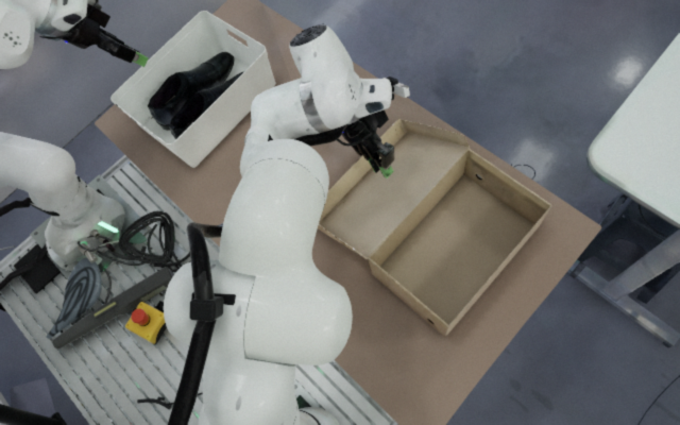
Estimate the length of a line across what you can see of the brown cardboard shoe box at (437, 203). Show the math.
Physical size ≈ 34.4 cm
Edges: (375, 277), (479, 155)
Size in pixels = sqrt((479 - 375)^2 + (277 - 155)^2) = 160 px
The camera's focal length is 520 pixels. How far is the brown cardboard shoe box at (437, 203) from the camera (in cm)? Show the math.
Depth = focal length * physical size / size in pixels = 520 * 34.4 / 160 = 111.8 cm
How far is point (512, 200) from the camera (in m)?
1.139
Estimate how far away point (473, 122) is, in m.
2.252
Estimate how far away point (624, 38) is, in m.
2.307
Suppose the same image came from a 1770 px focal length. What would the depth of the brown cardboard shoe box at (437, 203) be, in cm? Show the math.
Depth = focal length * physical size / size in pixels = 1770 * 34.4 / 160 = 380.6 cm
